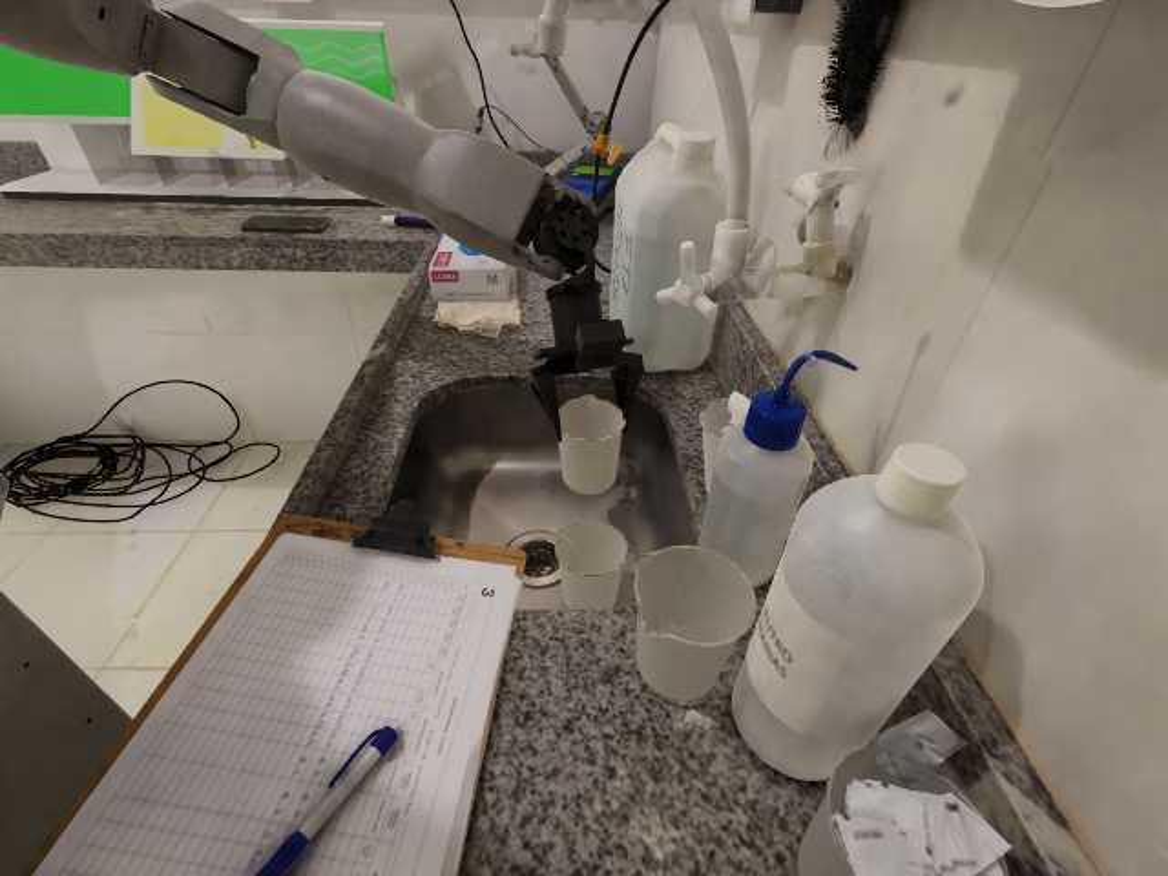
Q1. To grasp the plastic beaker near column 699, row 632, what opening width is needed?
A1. 77 millimetres

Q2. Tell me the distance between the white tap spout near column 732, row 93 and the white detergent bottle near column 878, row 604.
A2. 353 millimetres

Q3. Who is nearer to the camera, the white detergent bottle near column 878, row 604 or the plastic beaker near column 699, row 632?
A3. the white detergent bottle

